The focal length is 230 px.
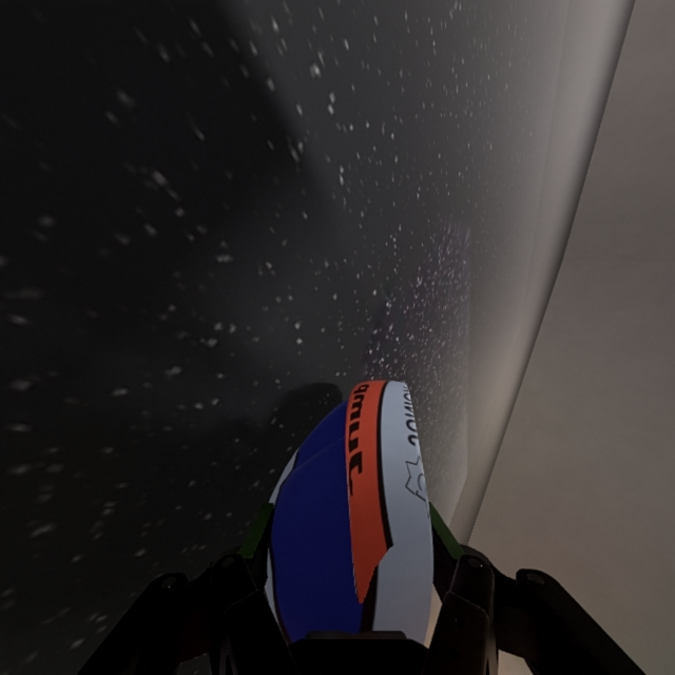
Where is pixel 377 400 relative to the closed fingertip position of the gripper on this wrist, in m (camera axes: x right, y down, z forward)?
(0.019, -0.067, 0.003)

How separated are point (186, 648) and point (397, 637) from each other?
70mm

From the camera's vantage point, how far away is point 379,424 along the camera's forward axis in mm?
126

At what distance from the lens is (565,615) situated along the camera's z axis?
0.232 feet

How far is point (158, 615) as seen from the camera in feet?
0.24

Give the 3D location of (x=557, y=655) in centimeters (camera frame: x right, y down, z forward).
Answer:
(7.1, 10.2, 7.4)

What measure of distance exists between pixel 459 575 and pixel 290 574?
2.63 inches

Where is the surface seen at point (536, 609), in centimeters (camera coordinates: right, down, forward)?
(6.5, 8.9, 7.6)

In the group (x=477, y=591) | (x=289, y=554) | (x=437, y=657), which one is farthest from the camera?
(x=289, y=554)

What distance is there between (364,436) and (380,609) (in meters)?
0.06

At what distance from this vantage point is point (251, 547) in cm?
9.9

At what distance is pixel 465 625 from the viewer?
0.06 meters

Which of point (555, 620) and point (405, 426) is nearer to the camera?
point (555, 620)

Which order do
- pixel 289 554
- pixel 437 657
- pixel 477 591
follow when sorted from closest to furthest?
pixel 437 657
pixel 477 591
pixel 289 554

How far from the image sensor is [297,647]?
0.07m

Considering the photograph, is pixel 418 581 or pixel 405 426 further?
pixel 405 426

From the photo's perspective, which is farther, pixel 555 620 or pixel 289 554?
pixel 289 554

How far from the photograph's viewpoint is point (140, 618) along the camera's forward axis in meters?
0.07

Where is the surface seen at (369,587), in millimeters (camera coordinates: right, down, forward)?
(11, 89, 82)

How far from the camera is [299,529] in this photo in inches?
4.15

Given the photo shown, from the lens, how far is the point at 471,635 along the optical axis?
0.06m

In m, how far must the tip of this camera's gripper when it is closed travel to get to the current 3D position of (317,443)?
0.04

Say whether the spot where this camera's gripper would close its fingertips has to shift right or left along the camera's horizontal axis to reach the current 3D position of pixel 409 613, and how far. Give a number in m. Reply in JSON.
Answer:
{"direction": "right", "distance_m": 0.019}

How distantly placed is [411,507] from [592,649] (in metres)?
0.05

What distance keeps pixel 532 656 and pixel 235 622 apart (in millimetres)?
97
